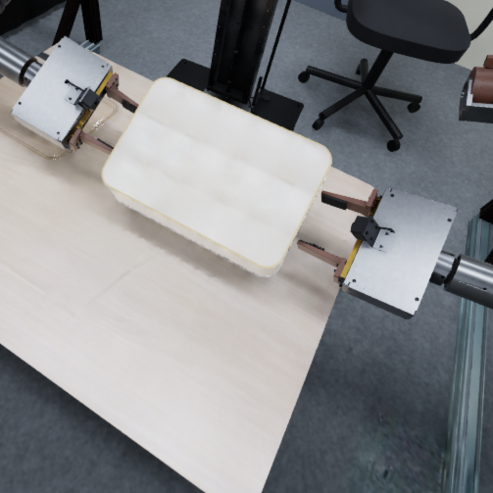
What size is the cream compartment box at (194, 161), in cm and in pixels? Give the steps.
Real size ~ 28.3 cm
Opposite edges: (126, 126), (305, 218)
Size in pixels = sqrt((305 - 126)**2 + (218 - 126)**2) = 201 px
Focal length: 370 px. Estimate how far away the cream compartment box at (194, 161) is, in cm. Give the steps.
Depth = focal length * real size / size in pixels = 370 * 28.3 / 201 = 52.1 cm
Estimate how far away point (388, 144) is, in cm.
173.8
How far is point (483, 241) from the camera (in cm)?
142.6
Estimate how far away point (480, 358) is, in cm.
116.8
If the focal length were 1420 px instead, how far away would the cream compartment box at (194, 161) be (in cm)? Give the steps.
Depth = focal length * real size / size in pixels = 1420 * 28.3 / 201 = 199.9 cm
